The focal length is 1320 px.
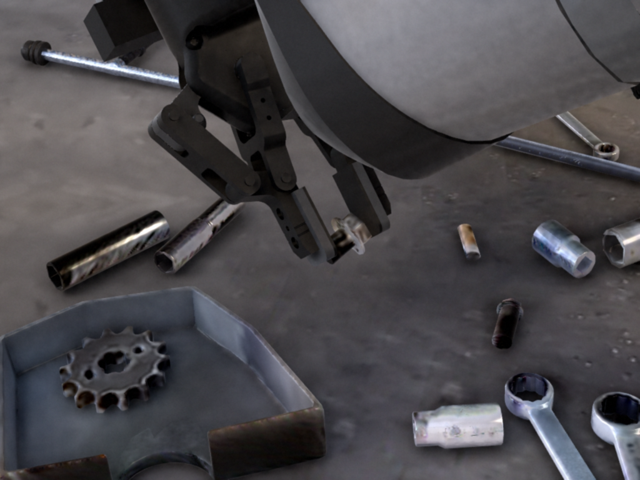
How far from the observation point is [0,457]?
610 millimetres

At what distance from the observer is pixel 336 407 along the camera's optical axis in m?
0.678

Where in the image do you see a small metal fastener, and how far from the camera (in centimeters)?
[349,236], 66.1 centimeters

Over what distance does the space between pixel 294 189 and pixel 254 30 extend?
81 mm

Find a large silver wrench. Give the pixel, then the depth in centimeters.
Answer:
(545,430), 64.6 centimeters

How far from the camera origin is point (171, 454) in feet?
2.124

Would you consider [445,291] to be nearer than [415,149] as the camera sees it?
No

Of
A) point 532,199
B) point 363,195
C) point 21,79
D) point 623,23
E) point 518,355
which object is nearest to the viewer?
point 623,23

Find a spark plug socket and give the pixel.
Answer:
(96, 259)

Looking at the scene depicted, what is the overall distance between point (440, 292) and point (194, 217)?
172 mm

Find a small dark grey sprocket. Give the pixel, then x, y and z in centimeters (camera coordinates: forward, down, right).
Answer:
(97, 387), at (67.4, 7.5, -11.4)

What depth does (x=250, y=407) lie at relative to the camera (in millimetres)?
668

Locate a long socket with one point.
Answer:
(195, 229)

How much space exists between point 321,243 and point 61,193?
0.905ft

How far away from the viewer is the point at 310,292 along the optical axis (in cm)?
75.9

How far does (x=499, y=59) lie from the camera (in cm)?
40.3

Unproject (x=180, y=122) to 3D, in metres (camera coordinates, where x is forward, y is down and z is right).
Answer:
(0.627, -0.056, -0.066)

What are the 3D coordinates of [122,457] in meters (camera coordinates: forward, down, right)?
(0.644, 0.106, -0.096)

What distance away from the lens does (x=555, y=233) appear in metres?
0.757

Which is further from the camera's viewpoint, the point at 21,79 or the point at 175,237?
the point at 21,79

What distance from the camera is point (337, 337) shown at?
2.375 ft

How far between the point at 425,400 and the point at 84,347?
0.600 ft

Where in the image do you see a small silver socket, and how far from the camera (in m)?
(554, 245), 0.753 m
